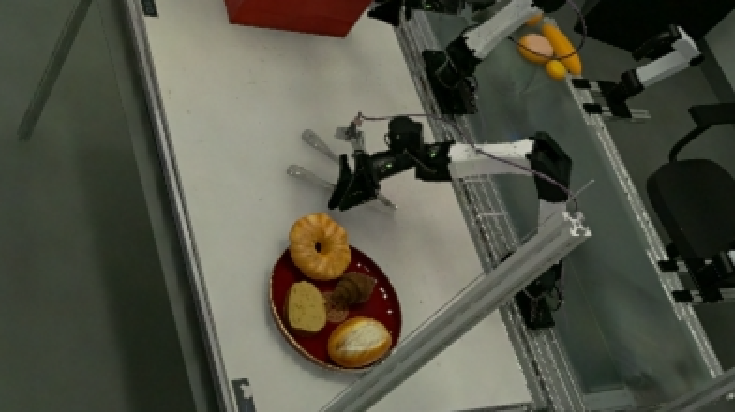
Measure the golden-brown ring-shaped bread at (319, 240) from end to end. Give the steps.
Real span ≈ 13.3 cm
Opposite edges: (319, 213), (319, 278)
Apparent span = 278 - 213 = 65 px
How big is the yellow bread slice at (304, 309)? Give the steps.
Real span ≈ 11.7 cm
Opposite edges: (304, 281), (304, 337)
Apparent span = 337 - 281 = 56 px
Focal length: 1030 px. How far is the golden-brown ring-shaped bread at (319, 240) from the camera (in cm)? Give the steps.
Depth = focal length * real span / apparent span = 1030 * 13.3 / 65 = 210.8 cm
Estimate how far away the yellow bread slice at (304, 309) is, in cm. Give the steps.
Depth = focal length * real span / apparent span = 1030 * 11.7 / 56 = 215.2 cm
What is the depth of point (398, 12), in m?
2.276
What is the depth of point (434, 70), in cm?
266.5
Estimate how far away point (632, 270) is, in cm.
265.2
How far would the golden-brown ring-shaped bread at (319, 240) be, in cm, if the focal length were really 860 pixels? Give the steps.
Depth = focal length * real span / apparent span = 860 * 13.3 / 65 = 176.0 cm
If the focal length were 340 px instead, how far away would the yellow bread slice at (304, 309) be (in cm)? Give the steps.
Depth = focal length * real span / apparent span = 340 * 11.7 / 56 = 71.0 cm
